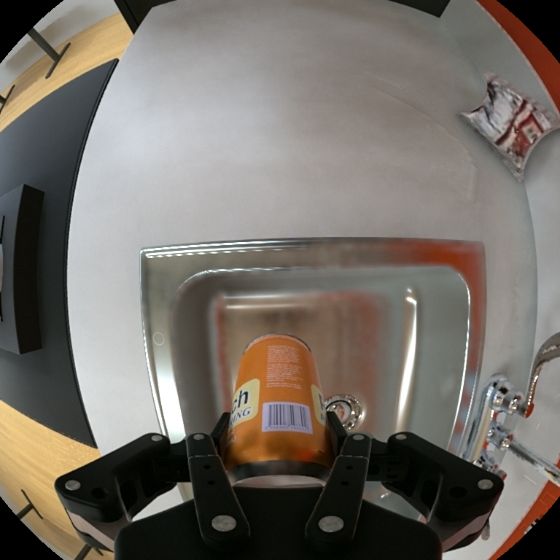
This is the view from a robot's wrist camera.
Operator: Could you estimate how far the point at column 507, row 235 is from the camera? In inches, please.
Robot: approximately 8.1 inches
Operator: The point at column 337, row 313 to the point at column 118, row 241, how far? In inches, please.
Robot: approximately 10.8 inches
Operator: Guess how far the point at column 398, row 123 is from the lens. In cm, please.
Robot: approximately 20.7 centimeters
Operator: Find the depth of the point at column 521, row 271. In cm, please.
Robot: approximately 20.6 centimeters
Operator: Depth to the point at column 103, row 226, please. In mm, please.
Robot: approximately 204 millimeters
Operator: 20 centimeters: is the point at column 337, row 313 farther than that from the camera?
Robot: yes
